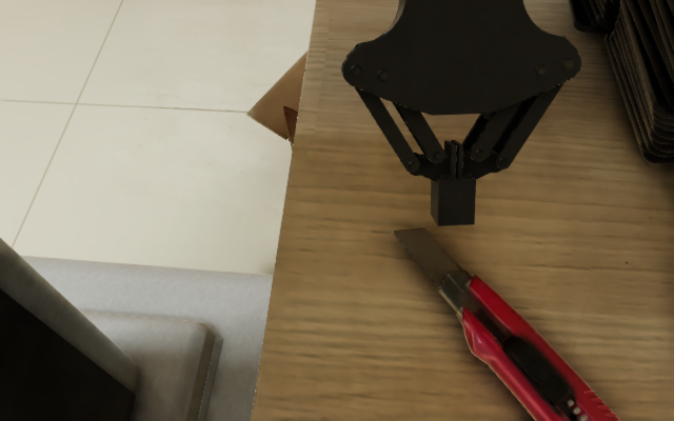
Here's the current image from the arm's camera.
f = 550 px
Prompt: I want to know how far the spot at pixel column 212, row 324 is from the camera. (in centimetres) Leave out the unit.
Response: 73.5

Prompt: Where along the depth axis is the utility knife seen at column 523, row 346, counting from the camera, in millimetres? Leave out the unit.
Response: 248

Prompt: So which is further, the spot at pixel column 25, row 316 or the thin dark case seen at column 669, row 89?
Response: spot at pixel column 25, row 316

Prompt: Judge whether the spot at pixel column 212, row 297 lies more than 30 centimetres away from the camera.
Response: yes

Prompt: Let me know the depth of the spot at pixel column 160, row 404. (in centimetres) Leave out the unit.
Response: 64.5

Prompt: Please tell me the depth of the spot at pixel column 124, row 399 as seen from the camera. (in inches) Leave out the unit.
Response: 24.3

